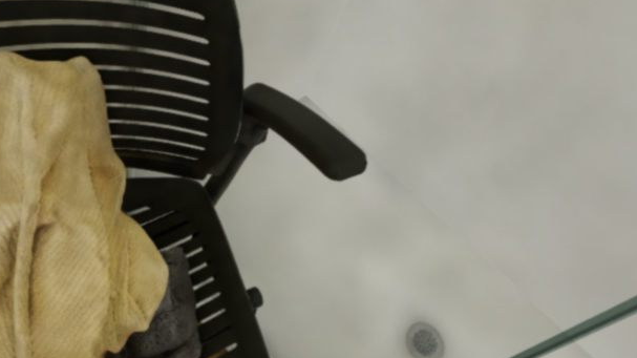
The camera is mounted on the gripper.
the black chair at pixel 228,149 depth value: 27 in
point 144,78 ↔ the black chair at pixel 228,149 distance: 5 in
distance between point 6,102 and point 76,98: 3 in
